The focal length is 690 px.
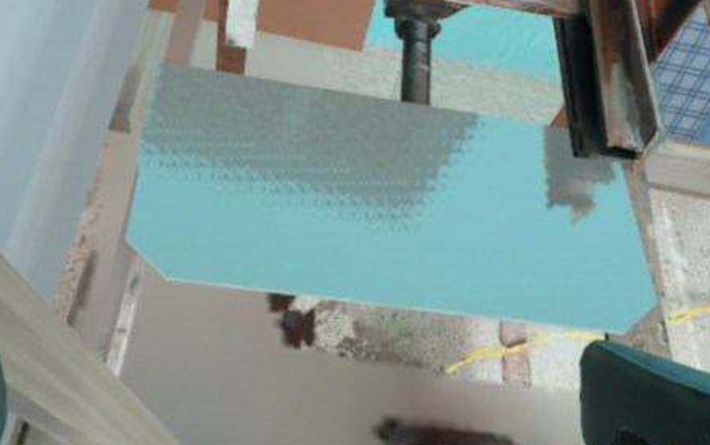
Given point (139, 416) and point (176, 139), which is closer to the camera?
point (139, 416)

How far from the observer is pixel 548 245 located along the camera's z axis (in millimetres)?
508

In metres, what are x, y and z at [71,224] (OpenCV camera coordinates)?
(-0.162, 0.001, 0.384)

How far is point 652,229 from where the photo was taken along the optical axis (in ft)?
1.796

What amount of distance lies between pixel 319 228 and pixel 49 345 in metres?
0.231

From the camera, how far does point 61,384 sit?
0.271 m

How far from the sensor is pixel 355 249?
0.464 meters

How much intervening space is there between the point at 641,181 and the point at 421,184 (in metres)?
0.192

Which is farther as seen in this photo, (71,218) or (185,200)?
(185,200)

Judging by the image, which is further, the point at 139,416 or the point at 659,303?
the point at 659,303

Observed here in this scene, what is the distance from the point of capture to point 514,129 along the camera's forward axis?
1.833 ft

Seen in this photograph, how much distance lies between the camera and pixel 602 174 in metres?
0.558

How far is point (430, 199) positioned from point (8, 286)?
327 millimetres

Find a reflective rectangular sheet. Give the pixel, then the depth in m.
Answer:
(338, 208), 0.477 m

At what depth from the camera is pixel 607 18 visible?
60.0cm

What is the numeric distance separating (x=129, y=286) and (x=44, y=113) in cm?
13.9

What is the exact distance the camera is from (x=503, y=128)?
556mm

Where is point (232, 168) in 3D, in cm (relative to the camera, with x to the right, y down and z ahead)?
(-8.5, -3.7, 47.1)
